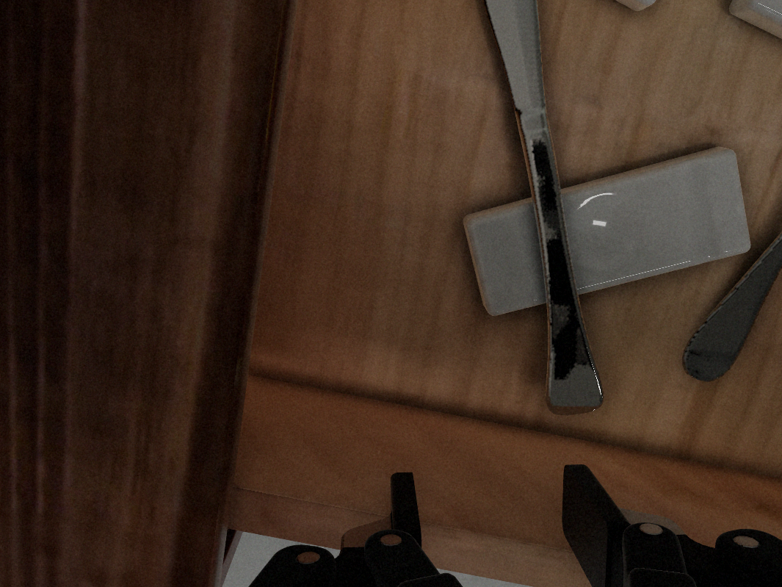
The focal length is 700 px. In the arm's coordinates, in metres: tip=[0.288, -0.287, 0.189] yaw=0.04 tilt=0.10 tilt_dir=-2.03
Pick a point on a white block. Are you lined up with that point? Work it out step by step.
White block: at (650, 202)
Spot straight below the gripper: (462, 381)
Error right in the picture ≈ 0.066 m
Error up in the picture ≈ 0.074 m
Picture right, in the arm's axes = (cos(yaw), sin(yaw)) = (cos(0.04), sin(0.04)) = (0.999, 0.040)
Picture up, in the arm's axes = (-sin(yaw), cos(yaw)) = (-0.040, 0.999)
Move = error right * picture right + error up * picture up = 0.066 * (0.999, 0.040) + 0.074 * (-0.040, 0.999) = (0.063, 0.077) m
New position = tip + move = (0.288, -0.287) + (0.063, 0.077) = (0.351, -0.210) m
Length of the move = sqrt(0.063^2 + 0.077^2) = 0.099 m
Lined up (within 0.02 m)? 0.099 >= 0.02, so no
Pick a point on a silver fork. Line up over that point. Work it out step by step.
Silver fork: at (707, 357)
Spot straight below the gripper: (462, 381)
Error right in the picture ≈ 0.098 m
Error up in the picture ≈ 0.010 m
Picture right, in the arm's axes = (cos(yaw), sin(yaw)) = (cos(0.04), sin(0.04)) = (0.999, 0.040)
Picture up, in the arm's axes = (-sin(yaw), cos(yaw)) = (-0.040, 0.999)
Move = error right * picture right + error up * picture up = 0.098 * (0.999, 0.040) + 0.010 * (-0.040, 0.999) = (0.098, 0.014) m
New position = tip + move = (0.288, -0.287) + (0.098, 0.014) = (0.386, -0.273) m
Length of the move = sqrt(0.098^2 + 0.014^2) = 0.099 m
Lined up to begin with (within 0.02 m)? 0.099 >= 0.02, so no
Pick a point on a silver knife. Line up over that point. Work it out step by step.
Silver knife: at (509, 26)
Spot straight below the gripper: (462, 381)
Error right in the picture ≈ 0.014 m
Error up in the picture ≈ 0.136 m
Picture right, in the arm's axes = (cos(yaw), sin(yaw)) = (cos(0.04), sin(0.04)) = (0.999, 0.040)
Picture up, in the arm's axes = (-sin(yaw), cos(yaw)) = (-0.040, 0.999)
Move = error right * picture right + error up * picture up = 0.014 * (0.999, 0.040) + 0.136 * (-0.040, 0.999) = (0.009, 0.136) m
New position = tip + move = (0.288, -0.287) + (0.009, 0.136) = (0.297, -0.151) m
Length of the move = sqrt(0.009^2 + 0.136^2) = 0.136 m
Lined up to begin with (within 0.02 m)? 0.136 >= 0.02, so no
